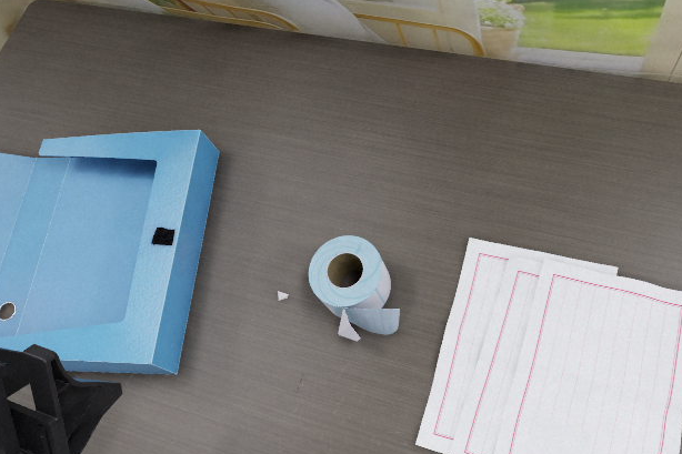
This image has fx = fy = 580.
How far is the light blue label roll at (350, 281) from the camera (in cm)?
68.7
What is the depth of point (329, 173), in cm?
79.5
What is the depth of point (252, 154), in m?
0.826
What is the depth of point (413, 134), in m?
0.799
